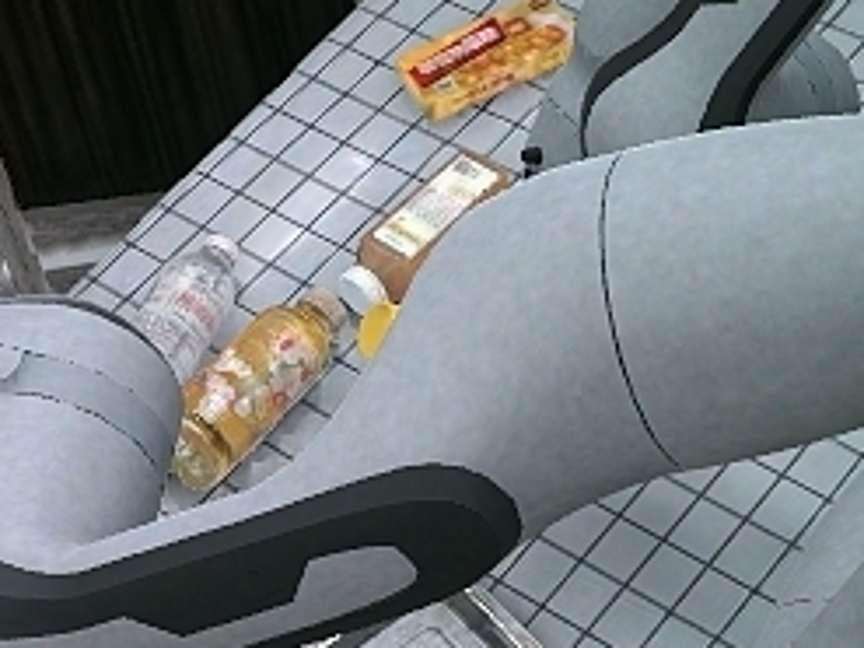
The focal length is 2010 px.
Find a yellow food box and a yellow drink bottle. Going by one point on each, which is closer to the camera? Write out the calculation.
Yellow food box: pixel (487, 61), depth ≈ 173.2 cm
Yellow drink bottle: pixel (215, 429), depth ≈ 149.1 cm
Depths: 149.1 < 173.2
Closer: yellow drink bottle
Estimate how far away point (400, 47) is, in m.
1.80
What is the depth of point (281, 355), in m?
1.52
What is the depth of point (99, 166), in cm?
250.7
